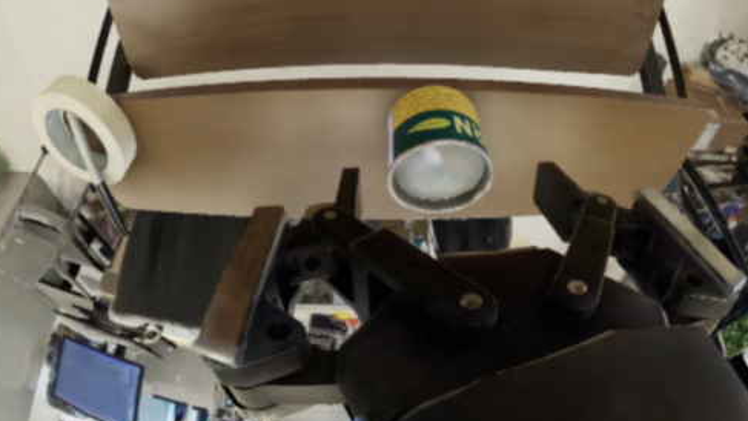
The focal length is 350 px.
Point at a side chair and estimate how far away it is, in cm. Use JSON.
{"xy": [39, 249], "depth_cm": 99.8}
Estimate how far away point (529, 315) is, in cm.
7.0
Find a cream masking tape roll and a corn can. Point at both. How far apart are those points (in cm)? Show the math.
Cream masking tape roll: pixel (97, 112), depth ≈ 21.1 cm
Corn can: pixel (430, 132), depth ≈ 19.5 cm
Gap across the image ≈ 25.1 cm
Depth gap = 21.1 − 19.5 = 1.6 cm
Straight-line distance = √(gap across the image² + depth gap²) = √(25.1² + 1.6²) = 25.2 cm
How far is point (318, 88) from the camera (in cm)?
23.2
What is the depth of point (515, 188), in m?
0.303
